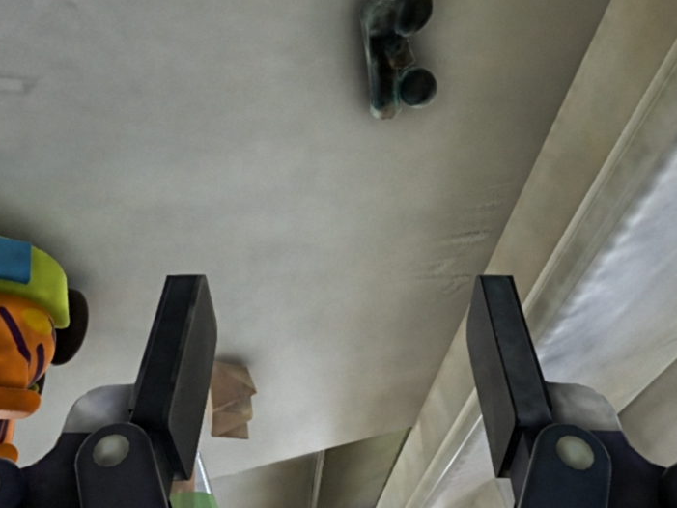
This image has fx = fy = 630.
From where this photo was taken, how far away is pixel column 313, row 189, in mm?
approx. 242 mm
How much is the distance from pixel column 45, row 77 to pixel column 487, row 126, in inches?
approx. 6 in
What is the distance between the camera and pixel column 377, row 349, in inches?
approx. 15 in
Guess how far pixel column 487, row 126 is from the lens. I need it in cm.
approx. 24 cm
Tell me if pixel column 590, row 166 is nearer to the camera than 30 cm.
yes
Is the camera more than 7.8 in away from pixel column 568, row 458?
no
